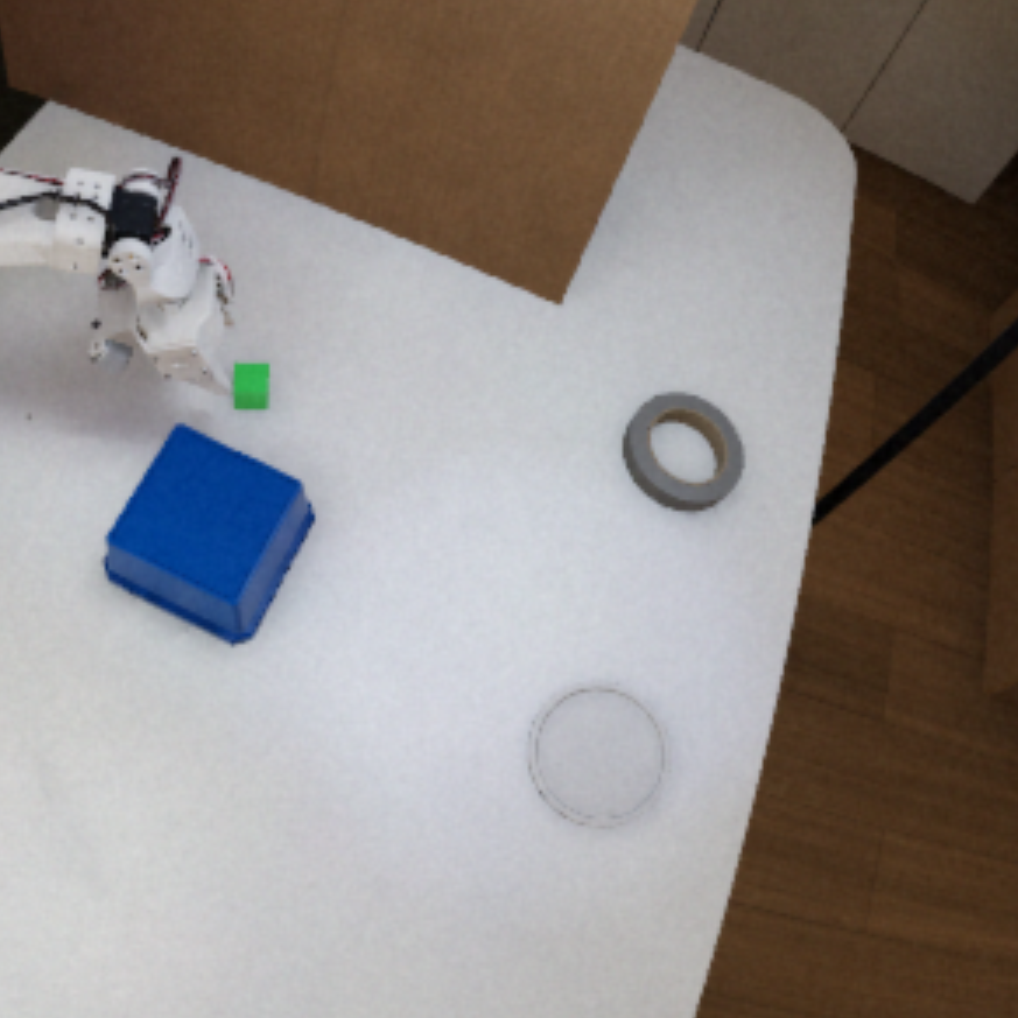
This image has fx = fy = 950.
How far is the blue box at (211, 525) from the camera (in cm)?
61.7
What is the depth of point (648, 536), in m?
0.692
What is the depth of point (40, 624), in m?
0.568
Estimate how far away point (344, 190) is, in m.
0.752
